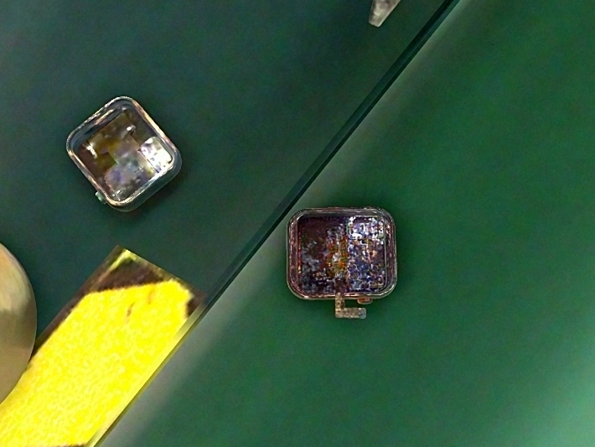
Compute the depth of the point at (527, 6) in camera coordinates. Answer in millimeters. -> 304 millimetres
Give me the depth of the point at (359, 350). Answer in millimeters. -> 269 millimetres
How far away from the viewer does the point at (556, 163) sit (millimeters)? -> 285 millimetres
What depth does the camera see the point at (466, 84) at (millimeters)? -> 296 millimetres
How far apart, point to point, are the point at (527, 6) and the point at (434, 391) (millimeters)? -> 172 millimetres
